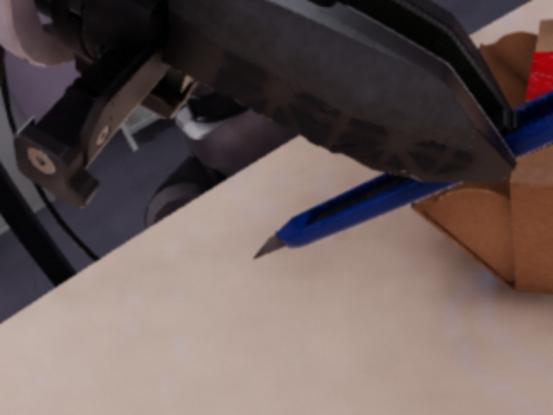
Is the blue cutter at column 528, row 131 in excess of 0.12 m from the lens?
No
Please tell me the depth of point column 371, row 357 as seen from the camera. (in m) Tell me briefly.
Estimated at 0.182 m.
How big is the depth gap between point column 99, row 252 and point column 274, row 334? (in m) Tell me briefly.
Just about 1.671 m.
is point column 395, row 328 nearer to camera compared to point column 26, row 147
No
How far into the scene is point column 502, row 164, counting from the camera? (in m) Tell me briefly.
Close to 0.097 m.
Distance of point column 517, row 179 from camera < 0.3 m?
Yes
